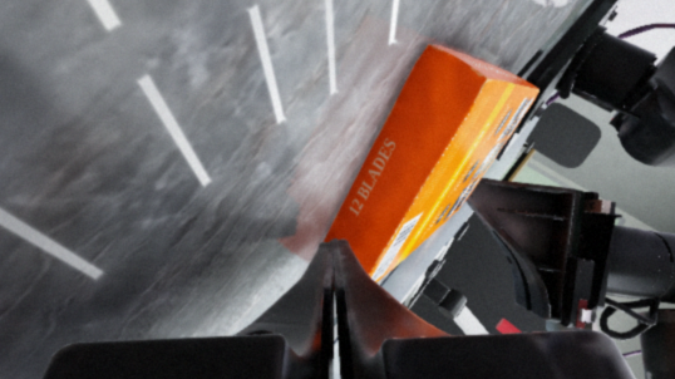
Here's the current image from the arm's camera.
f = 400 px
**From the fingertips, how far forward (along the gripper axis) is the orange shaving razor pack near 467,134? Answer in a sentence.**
The along-axis distance from the fingertips to the orange shaving razor pack near 467,134 works out to 29 mm.

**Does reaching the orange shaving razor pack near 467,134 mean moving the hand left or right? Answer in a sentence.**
Relative to the gripper, the orange shaving razor pack near 467,134 is on the right.

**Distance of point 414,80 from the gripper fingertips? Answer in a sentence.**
The straight-line distance between the gripper tips and point 414,80 is 61 mm.

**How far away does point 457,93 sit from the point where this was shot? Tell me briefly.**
Point 457,93 has a depth from the camera of 127 mm.

